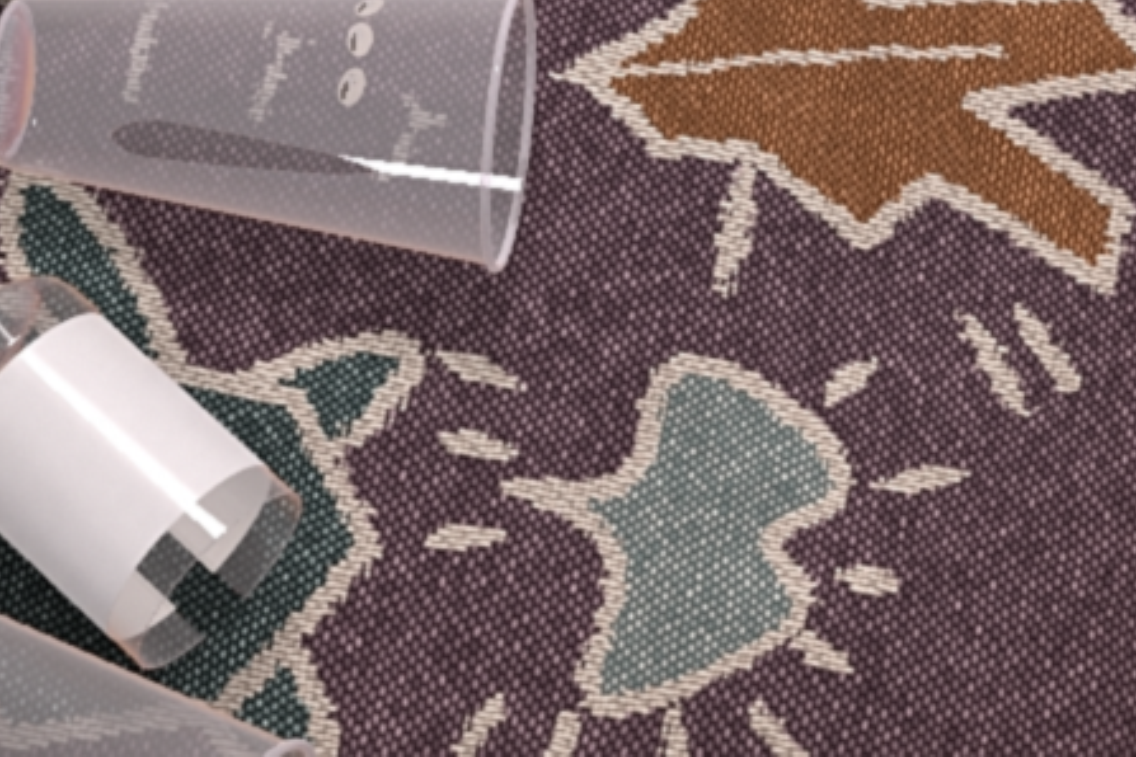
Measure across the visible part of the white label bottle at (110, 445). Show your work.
True size ~ 5.9 cm
Edges: (15, 548), (172, 380)
Apparent size = sqrt((172 - 15)**2 + (548 - 380)**2) = 230 px
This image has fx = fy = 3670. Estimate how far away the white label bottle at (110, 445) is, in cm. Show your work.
Distance = focal length * true size / apparent size = 3670 * 5.9 / 230 = 94.1 cm
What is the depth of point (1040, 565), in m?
1.00
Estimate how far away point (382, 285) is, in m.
1.03
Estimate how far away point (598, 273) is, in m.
1.03
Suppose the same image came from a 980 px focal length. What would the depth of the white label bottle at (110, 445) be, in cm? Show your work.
Distance = focal length * true size / apparent size = 980 * 5.9 / 230 = 25.1 cm
